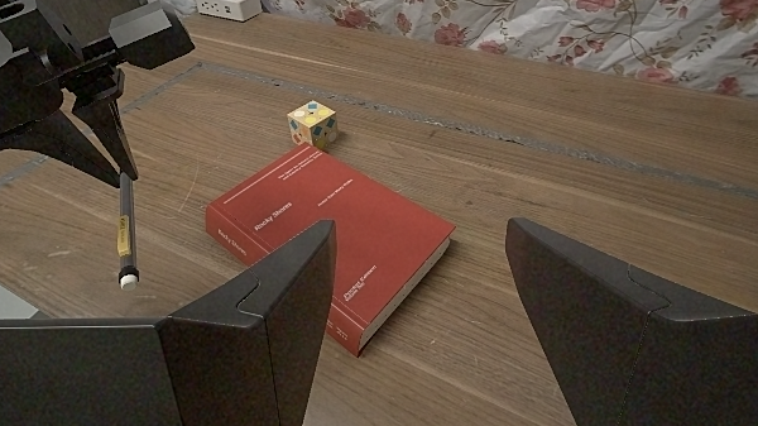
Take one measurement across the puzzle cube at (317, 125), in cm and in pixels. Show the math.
Physical size ~ 6.9 cm
Endpoints: (290, 131), (337, 121)
Size in pixels = sqrt((337 - 290)**2 + (131 - 121)**2) = 48 px
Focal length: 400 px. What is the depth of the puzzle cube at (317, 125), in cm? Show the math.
Depth = focal length * physical size / size in pixels = 400 * 6.9 / 48 = 57.5 cm
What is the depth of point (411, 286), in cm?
40.1
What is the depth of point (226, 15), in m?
0.943
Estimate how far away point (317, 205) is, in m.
0.450
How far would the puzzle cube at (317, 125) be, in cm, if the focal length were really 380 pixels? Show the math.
Depth = focal length * physical size / size in pixels = 380 * 6.9 / 48 = 54.6 cm
